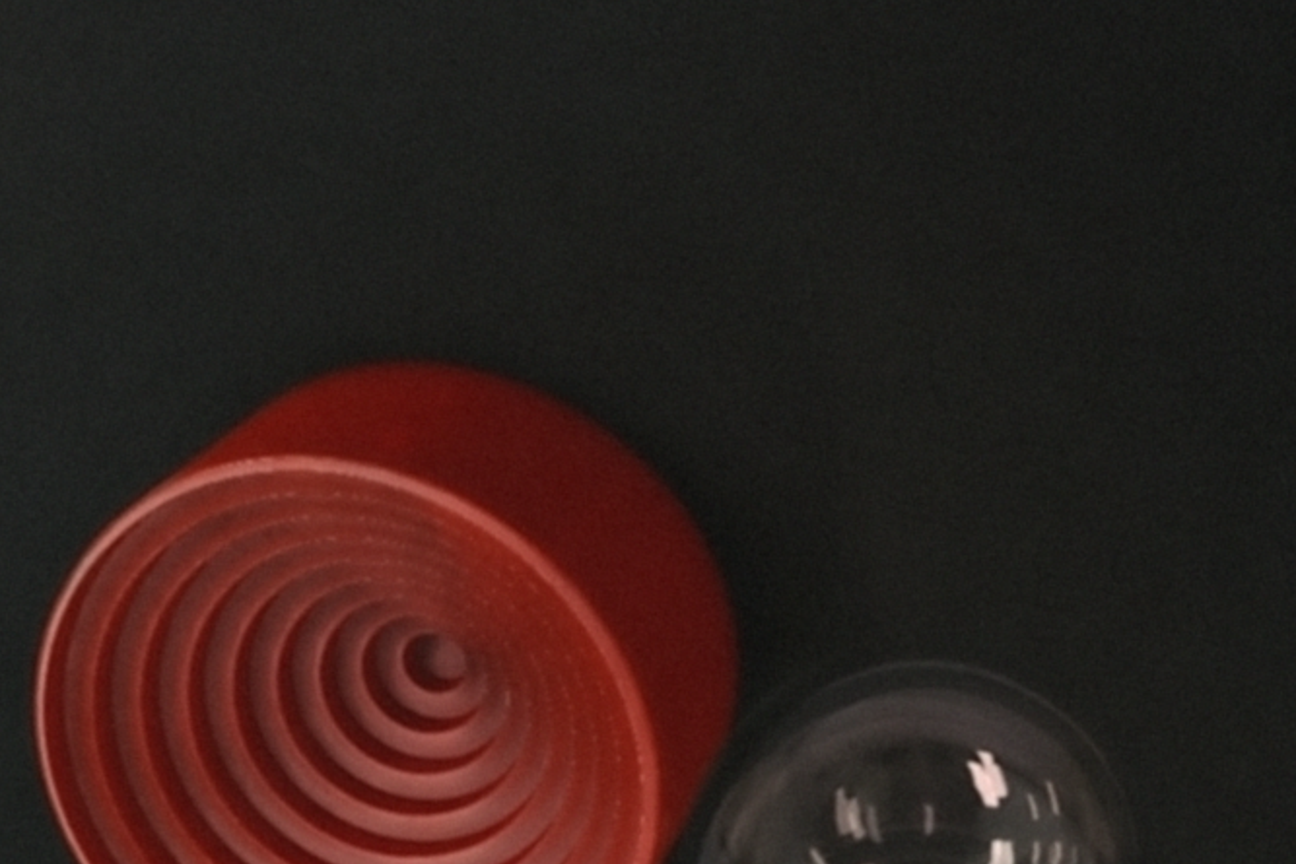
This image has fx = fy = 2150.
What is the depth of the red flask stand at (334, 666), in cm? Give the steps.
Real span ~ 9.3 cm
Edge pixels: (102, 534), (664, 856)
Apparent span = sqrt((664 - 102)**2 + (856 - 534)**2) = 648 px
Depth = focal length * real span / apparent span = 2150 * 9.3 / 648 = 30.9 cm
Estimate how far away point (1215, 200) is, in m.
0.320
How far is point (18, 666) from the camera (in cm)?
37.2
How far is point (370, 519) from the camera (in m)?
0.311
